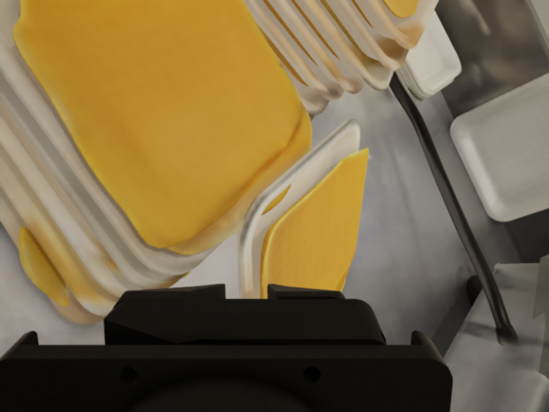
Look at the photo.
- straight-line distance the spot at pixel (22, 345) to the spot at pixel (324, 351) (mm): 69
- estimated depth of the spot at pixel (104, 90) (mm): 189
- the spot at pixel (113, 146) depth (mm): 179
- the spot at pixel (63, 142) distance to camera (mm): 165
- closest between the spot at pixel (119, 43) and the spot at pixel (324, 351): spot at pixel (324, 351)
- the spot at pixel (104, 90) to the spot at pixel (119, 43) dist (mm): 26
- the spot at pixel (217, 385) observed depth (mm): 105
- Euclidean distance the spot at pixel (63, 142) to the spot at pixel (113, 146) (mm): 18
